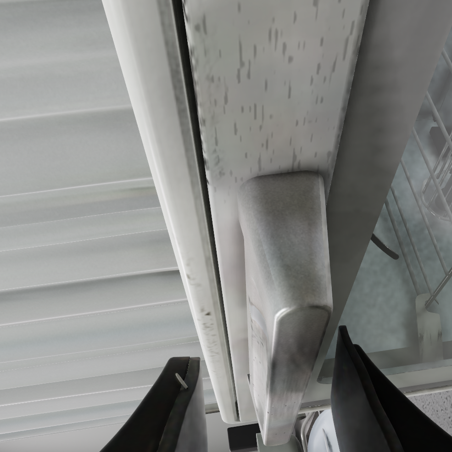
<question>Before approaching the spot at (179, 268), how far must I move horizontally and vertically to be lined up in inches? A rough figure will do. Leave out the unit. Positive means right and down.</question>
<answer>[-1, -1]</answer>
<question>Robot, is the spot at (251, 378) under 5 inches from your finger tips?</question>
<answer>yes</answer>
<question>Is the gripper going to be short of the spot at (260, 389) even after moving 3 inches in the direction it points?</question>
<answer>no</answer>
